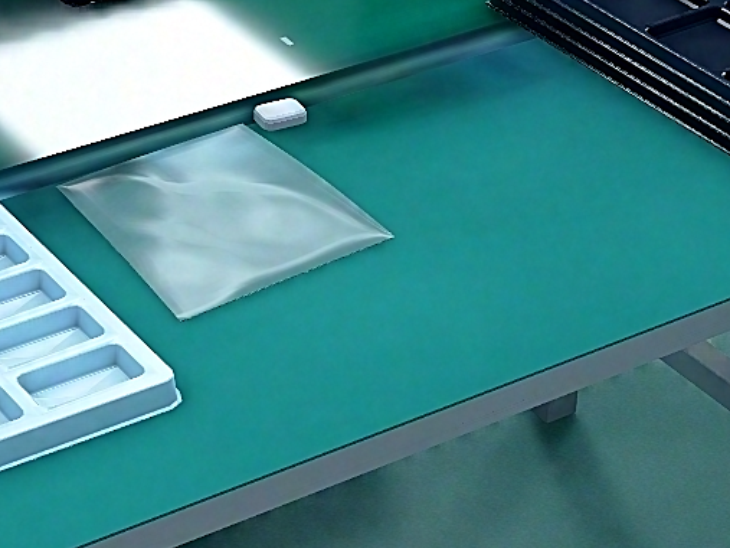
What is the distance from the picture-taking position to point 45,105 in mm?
1634

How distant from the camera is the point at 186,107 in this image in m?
1.636

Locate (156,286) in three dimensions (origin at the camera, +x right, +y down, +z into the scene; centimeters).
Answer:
(-12.1, 0.7, 144.8)

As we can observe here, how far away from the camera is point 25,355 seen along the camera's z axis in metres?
1.384

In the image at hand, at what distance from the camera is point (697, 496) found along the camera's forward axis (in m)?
2.520

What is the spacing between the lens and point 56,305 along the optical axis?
1.402 m

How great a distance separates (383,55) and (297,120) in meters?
0.118

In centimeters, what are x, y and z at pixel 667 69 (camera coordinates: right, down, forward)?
(19.6, -13.2, 162.4)

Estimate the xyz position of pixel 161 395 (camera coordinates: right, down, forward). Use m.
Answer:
(-0.109, 0.065, 1.344)

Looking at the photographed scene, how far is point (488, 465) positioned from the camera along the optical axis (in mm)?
2557

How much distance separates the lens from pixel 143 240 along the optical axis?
1483 mm

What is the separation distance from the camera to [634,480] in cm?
254.0

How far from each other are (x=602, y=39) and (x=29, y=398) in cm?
52.9

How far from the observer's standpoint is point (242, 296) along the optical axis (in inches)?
56.76
